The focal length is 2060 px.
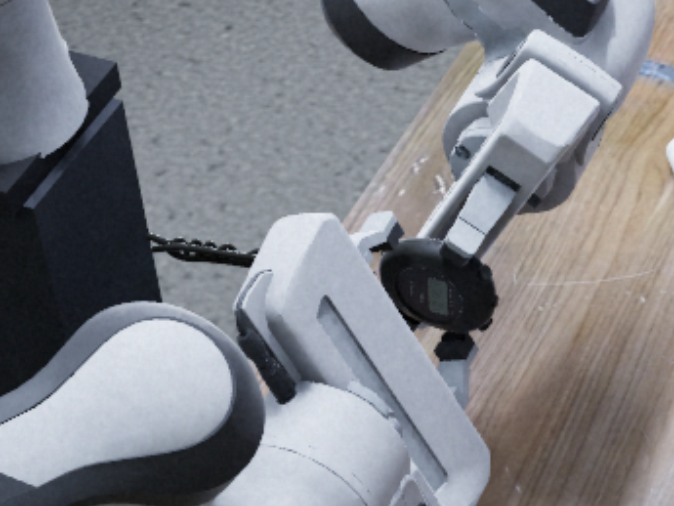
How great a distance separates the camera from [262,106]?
303.7cm

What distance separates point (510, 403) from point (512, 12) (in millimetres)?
309

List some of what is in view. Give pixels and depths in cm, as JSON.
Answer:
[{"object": "black stopwatch", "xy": [419, 264], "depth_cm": 115.8}]

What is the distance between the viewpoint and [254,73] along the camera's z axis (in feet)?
10.15

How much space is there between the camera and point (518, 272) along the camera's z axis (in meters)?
1.51

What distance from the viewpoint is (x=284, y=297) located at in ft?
3.47

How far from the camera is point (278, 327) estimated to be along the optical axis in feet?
3.48

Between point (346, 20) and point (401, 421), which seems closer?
point (401, 421)

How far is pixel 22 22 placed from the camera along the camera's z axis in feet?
5.12

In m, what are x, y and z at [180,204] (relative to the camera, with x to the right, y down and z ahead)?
(-0.220, -0.069, 2.897)

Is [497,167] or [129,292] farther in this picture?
[129,292]

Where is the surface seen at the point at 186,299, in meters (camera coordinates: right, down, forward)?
(-0.201, 0.063, 2.759)

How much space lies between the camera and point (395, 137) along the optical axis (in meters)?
2.96

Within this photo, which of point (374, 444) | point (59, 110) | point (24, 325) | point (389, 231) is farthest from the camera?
point (24, 325)

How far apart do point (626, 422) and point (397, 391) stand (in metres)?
0.33

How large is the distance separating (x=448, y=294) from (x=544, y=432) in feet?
0.89

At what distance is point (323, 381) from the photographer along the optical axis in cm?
107.6

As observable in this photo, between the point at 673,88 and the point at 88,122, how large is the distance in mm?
474
